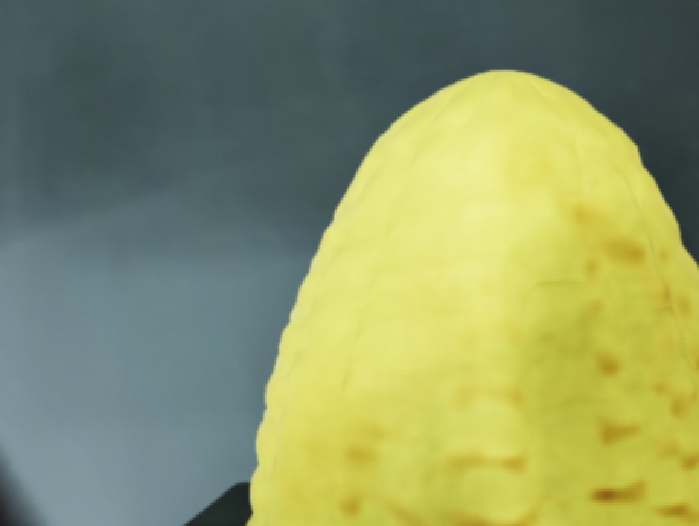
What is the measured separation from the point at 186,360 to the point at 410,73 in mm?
44

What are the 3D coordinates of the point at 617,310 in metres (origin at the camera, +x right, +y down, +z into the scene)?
(0.017, 0.003, 0.083)

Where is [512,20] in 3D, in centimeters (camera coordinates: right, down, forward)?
(1.9, -2.9, 15.3)

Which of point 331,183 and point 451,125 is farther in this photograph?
point 331,183

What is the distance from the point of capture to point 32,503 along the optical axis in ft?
0.531

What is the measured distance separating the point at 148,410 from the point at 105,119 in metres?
0.036

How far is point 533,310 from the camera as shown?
0.082 metres

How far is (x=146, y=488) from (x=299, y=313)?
0.075m

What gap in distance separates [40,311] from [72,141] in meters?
0.021

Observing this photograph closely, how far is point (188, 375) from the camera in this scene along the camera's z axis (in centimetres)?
15.9

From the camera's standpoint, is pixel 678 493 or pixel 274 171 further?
pixel 274 171

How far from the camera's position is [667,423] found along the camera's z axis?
0.082m

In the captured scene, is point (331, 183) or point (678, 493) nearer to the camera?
point (678, 493)

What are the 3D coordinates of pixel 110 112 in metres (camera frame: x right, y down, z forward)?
(-0.028, -0.018, 0.155)

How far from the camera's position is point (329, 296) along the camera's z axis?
8.9 cm

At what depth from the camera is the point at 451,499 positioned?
0.262 ft

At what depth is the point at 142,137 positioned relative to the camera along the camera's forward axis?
0.156 metres

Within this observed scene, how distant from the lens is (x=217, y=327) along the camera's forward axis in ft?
0.520

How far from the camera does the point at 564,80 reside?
6.08 inches

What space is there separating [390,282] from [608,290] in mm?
14
